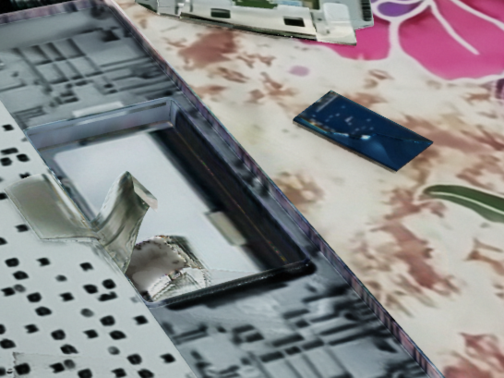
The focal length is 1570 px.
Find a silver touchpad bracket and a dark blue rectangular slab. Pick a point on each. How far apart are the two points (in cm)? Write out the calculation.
Silver touchpad bracket: pixel (276, 1), depth: about 79.0 cm
Dark blue rectangular slab: pixel (364, 125), depth: about 70.6 cm
Gap across the image: about 6.4 cm
Depth gap = 79.0 - 70.6 = 8.4 cm
Total distance = sqrt(gap across the image^2 + depth gap^2) = sqrt(6.4^2 + 8.4^2) = 10.6 cm
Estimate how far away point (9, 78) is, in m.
0.685
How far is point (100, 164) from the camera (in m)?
0.656
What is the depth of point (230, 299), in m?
0.579
